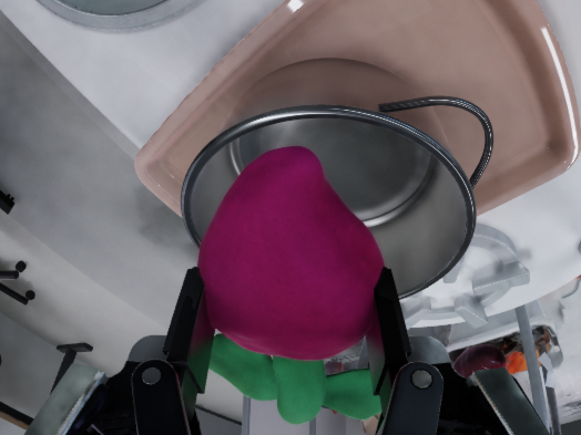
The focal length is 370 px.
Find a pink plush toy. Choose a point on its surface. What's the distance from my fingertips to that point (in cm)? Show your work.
Where the fingertips would meet: pixel (290, 280), depth ≈ 12.6 cm
Pink plush toy: pixel (274, 324), depth ≈ 10.0 cm
Forward = object depth - fingertip depth = 10.0 - 12.6 = -2.6 cm
Right of the fingertips ≈ -0.4 cm
Down from the fingertips ≈ 0.8 cm
Total distance = √(forward² + right² + down²) = √((-2.6)² + (-0.4)² + 0.8²) = 2.7 cm
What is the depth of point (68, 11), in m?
0.17
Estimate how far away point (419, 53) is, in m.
0.14
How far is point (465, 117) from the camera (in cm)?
16.4
